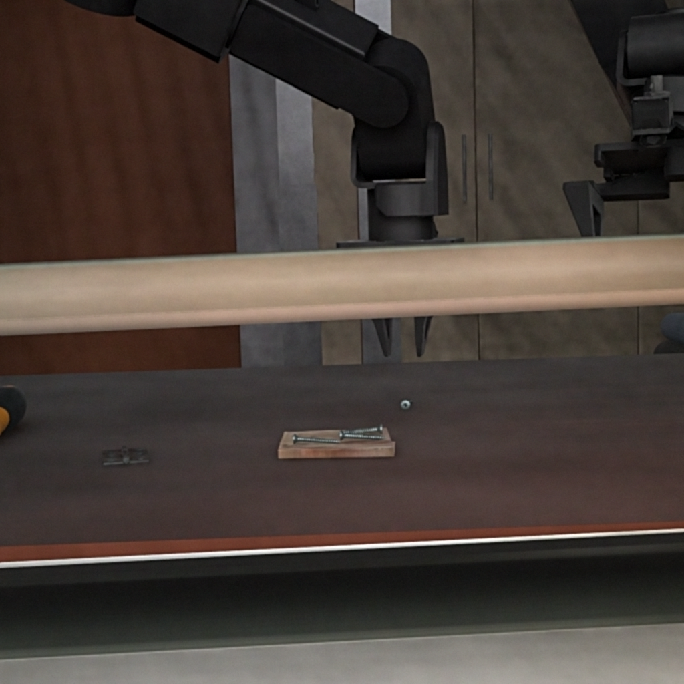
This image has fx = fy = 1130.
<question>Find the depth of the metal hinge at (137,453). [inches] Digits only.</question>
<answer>32.6</answer>
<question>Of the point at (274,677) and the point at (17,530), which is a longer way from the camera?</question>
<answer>point at (17,530)</answer>
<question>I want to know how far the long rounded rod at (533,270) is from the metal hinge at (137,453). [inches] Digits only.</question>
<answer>15.5</answer>
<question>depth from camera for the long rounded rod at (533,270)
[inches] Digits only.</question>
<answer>21.3</answer>
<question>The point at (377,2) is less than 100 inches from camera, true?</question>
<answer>yes</answer>
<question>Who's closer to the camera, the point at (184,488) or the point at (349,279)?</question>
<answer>point at (349,279)</answer>
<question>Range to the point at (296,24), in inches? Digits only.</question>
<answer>35.1</answer>
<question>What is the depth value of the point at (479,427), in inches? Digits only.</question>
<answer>35.3</answer>
